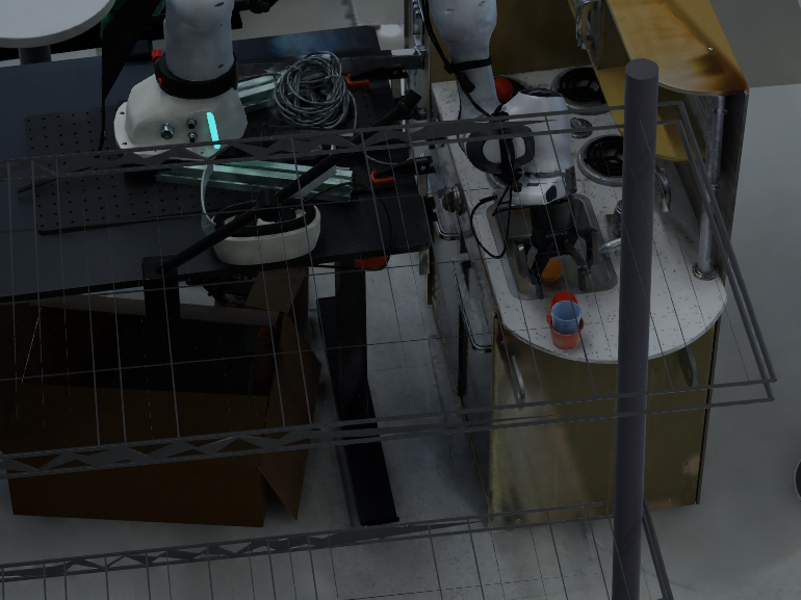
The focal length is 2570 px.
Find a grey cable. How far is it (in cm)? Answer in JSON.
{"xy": [326, 68], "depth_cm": 445.2}
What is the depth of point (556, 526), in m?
4.704
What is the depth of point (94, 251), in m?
4.205
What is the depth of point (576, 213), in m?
4.527
